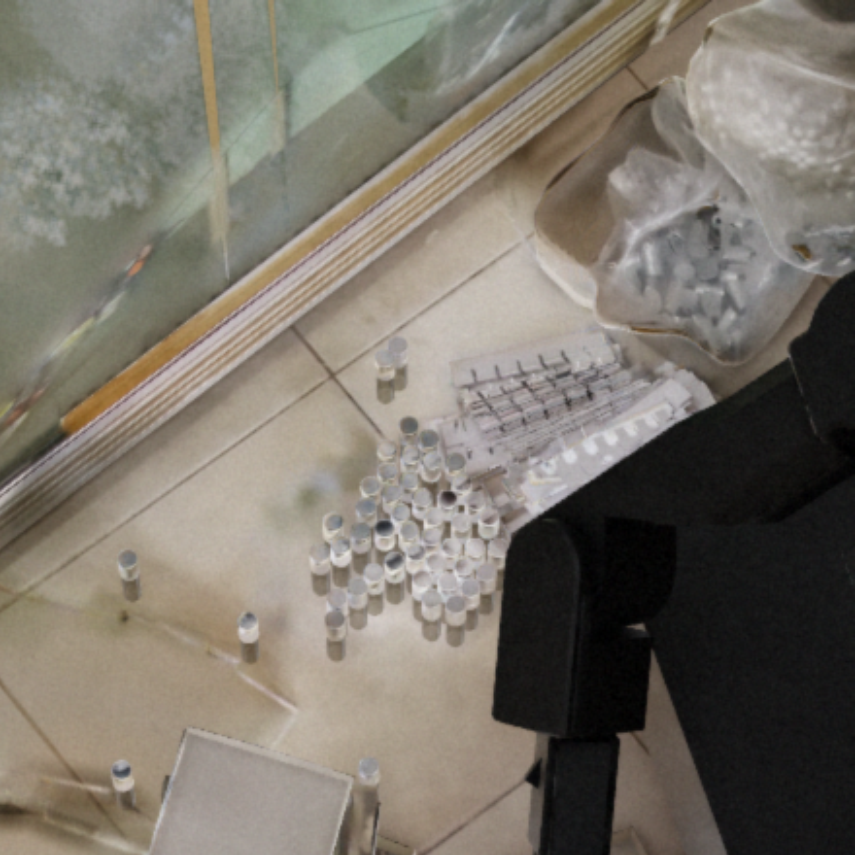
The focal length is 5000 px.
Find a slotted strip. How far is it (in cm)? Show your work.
Location: (636, 420)
Edge pixels: (559, 478), (683, 388)
Span in pixels = √((683 − 559)² + (478 − 388)²) = 153 px
Physical span ≈ 13.8 cm
Distance = focal length × physical span ÷ span in pixels = 5000 × 13.8 ÷ 153 = 451.0 cm
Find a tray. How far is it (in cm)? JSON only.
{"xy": [239, 828], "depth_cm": 414.7}
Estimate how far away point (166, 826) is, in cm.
413.8
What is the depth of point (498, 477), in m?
4.364
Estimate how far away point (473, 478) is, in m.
4.371
